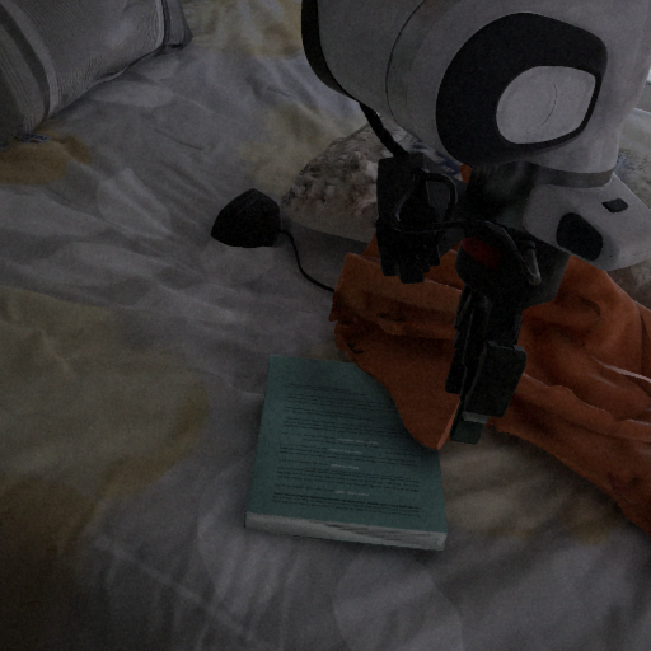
Q1. Is it the black alarm clock at pixel column 240, row 216 or the teal book at pixel column 336, row 443 that's closer to the camera?
A1. The teal book

Q2. Is it the spot at pixel column 62, row 82 or the spot at pixel column 303, row 482 that's closer to the camera?
A2. The spot at pixel column 303, row 482

Q3. Is it the spot at pixel column 187, row 169 or the spot at pixel column 94, row 315 that's closer to the camera?
A3. The spot at pixel column 94, row 315

Q4. Is it the spot at pixel column 384, row 401 or the spot at pixel column 568, row 636 that's closer to the camera?
A4. The spot at pixel column 568, row 636

Q5. Could you estimate how far the spot at pixel column 70, row 552 is from the camera?
A5. 28.7 inches

